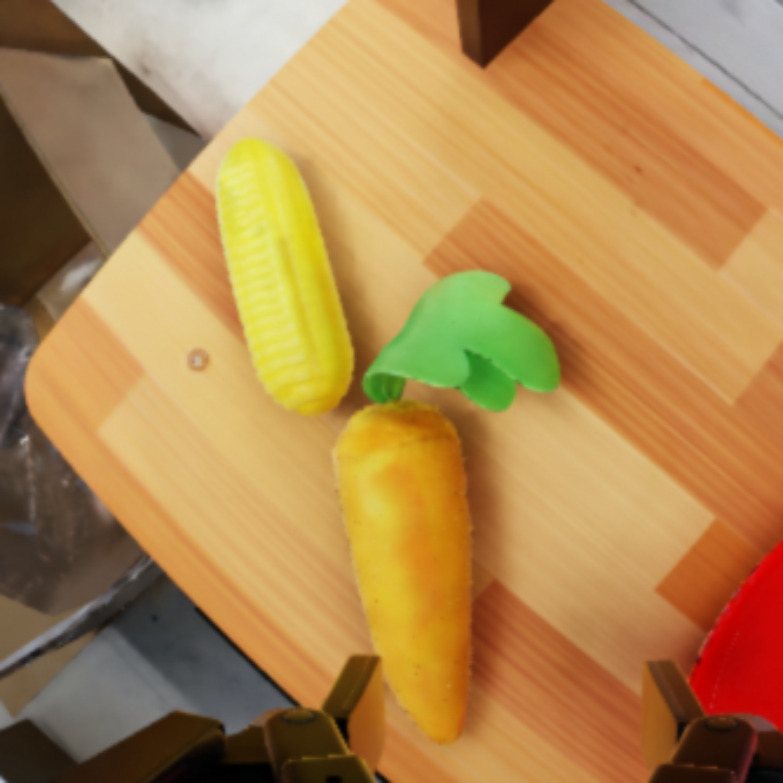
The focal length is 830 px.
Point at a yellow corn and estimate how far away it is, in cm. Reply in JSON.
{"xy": [291, 331], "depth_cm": 23.0}
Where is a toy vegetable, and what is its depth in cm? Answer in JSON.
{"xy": [413, 484], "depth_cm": 21.6}
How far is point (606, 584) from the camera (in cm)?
24.3
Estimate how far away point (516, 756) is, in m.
0.233
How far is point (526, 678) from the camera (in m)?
0.238
